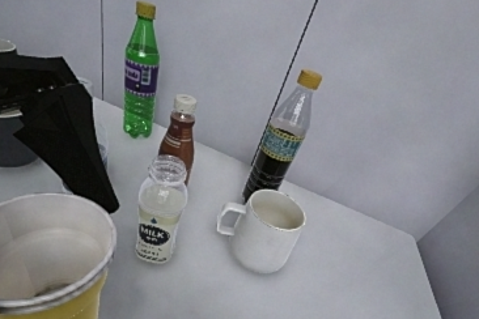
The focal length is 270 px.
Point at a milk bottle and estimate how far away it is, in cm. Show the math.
Position in the image: (156, 238)
Opposite edges: (138, 206), (183, 210)
Apparent size = √((183 − 138)² + (210 − 206)²) = 45 px
Actual size ≈ 4.9 cm
Distance = focal length × actual size ÷ apparent size = 270 × 4.9 ÷ 45 = 29.4 cm
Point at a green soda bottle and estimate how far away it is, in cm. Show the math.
Position in the image: (147, 54)
Opposite edges: (124, 69), (158, 69)
Apparent size = 158 − 124 = 34 px
Actual size ≈ 5.9 cm
Distance = focal length × actual size ÷ apparent size = 270 × 5.9 ÷ 34 = 46.9 cm
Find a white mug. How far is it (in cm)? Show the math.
Position in the image: (255, 239)
Opposite edges: (221, 208), (294, 245)
Apparent size = √((294 − 221)² + (245 − 208)²) = 82 px
Actual size ≈ 11.1 cm
Distance = focal length × actual size ÷ apparent size = 270 × 11.1 ÷ 82 = 36.5 cm
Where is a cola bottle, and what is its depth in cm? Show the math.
Position in the image: (288, 132)
Opposite edges: (265, 131), (299, 148)
Apparent size = √((299 − 265)² + (148 − 131)²) = 38 px
Actual size ≈ 5.8 cm
Distance = focal length × actual size ÷ apparent size = 270 × 5.8 ÷ 38 = 41.2 cm
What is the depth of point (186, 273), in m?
0.358
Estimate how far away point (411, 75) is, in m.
0.434
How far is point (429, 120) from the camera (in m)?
0.459
